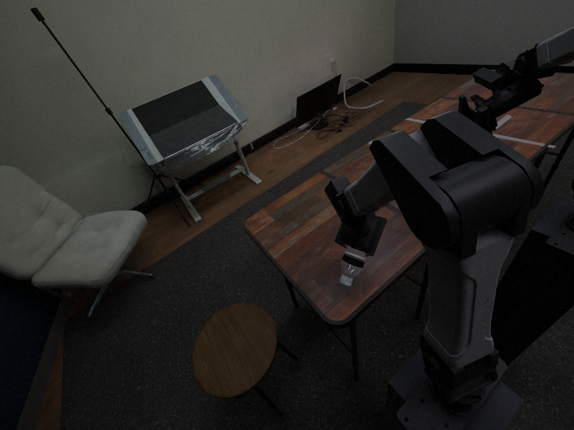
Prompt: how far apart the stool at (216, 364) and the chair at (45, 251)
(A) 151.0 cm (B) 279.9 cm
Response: (A)

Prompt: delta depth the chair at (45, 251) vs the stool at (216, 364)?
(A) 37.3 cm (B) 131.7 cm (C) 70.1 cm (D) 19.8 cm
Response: (C)

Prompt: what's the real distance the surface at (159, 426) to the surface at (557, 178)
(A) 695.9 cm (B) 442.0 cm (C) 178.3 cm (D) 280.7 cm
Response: (D)

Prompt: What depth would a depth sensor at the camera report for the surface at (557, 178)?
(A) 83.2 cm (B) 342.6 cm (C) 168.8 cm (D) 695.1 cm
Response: (C)

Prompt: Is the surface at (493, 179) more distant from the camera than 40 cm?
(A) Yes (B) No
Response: (B)

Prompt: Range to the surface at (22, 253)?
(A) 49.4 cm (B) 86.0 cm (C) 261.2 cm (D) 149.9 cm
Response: (D)

